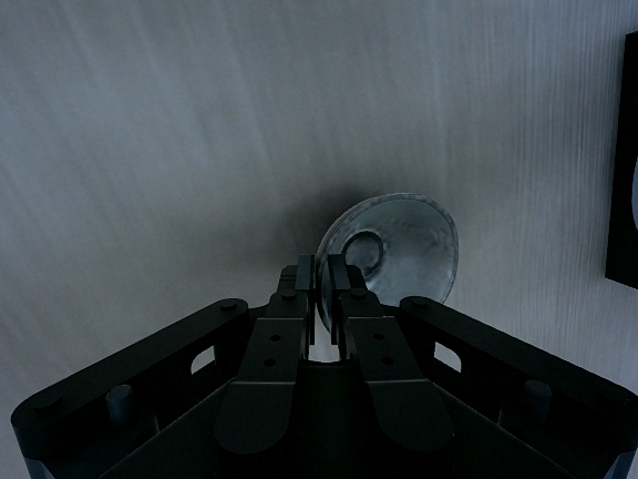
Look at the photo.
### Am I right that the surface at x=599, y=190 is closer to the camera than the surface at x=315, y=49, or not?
no

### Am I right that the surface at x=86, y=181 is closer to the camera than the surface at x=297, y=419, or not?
no

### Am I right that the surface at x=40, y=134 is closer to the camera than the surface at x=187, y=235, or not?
yes

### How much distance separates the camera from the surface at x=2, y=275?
135mm

